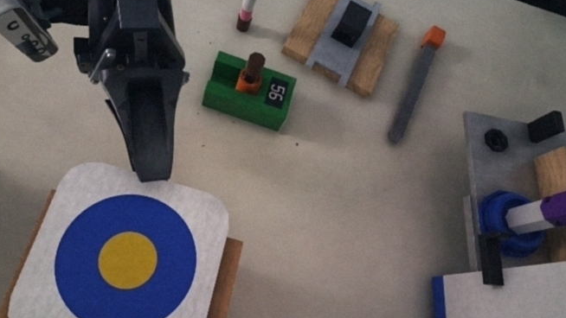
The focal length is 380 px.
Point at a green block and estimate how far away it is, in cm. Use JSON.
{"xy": [272, 110], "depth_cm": 40.3}
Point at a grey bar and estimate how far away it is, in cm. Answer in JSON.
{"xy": [406, 104], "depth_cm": 46.9}
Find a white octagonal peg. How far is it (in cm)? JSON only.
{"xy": [520, 210], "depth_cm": 35.6}
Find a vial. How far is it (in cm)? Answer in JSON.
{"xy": [246, 7], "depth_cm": 43.2}
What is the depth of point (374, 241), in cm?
41.4
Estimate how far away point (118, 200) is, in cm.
26.8
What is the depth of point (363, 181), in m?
0.435
